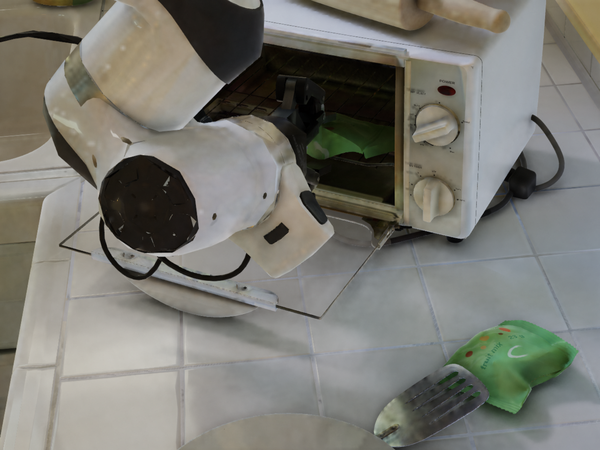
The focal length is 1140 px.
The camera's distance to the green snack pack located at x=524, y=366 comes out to 0.918 m.
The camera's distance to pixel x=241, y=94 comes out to 1.254 m.
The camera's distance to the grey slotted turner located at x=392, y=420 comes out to 0.894 m.
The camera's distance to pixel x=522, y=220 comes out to 1.129 m.
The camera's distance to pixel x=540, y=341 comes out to 0.932 m.
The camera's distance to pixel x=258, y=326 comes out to 1.012 m.
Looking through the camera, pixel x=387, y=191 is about 1.116 m away.
